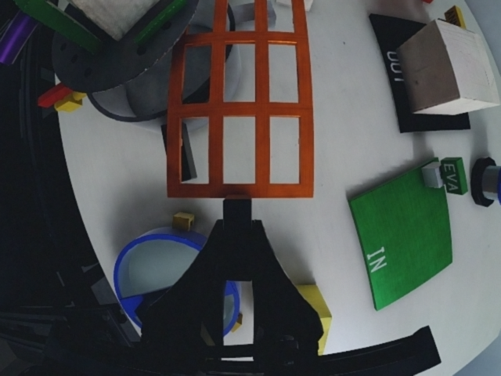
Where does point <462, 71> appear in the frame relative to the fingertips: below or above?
Above
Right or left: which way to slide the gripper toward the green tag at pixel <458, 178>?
Right
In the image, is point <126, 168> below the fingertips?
No
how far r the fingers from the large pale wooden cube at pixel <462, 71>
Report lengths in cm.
22.9 cm
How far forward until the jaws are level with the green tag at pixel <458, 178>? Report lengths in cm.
4.2 cm
